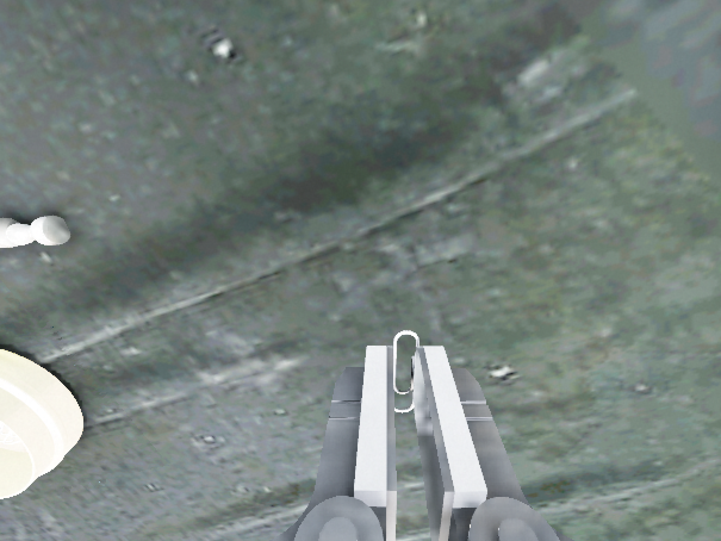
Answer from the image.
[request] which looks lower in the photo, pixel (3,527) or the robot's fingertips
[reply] Pixel (3,527)
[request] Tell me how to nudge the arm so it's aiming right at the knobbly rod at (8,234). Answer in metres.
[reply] Left 0.142 m, up 0.026 m
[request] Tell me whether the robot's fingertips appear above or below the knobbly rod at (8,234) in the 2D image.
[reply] Below
